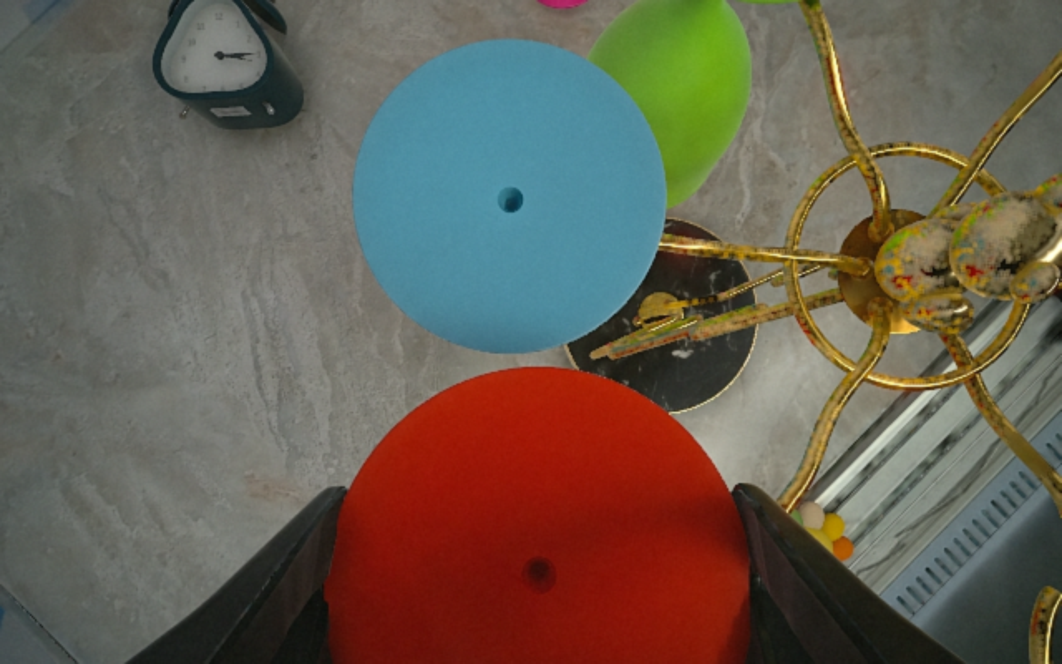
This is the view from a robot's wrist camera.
Q1. Can I get the width of the blue wine glass seen at x=558, y=163 (centimetres)? Use a full sentence.
A1. To fit around the blue wine glass seen at x=558, y=163, the fingers should spread 7.5 centimetres.

Q2. What's the camera depth reading for the dark teal alarm clock seen at x=223, y=72 (centimetres)? Use a full sentence.
A2. The distance from the camera to the dark teal alarm clock seen at x=223, y=72 is 39.1 centimetres.

